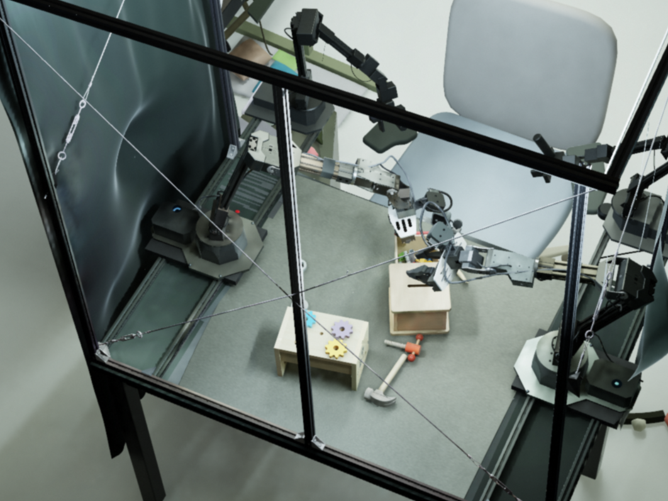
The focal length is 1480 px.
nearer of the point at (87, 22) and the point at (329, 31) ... the point at (87, 22)
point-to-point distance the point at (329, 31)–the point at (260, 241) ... 0.6 m
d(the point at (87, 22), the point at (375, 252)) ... 1.4 m
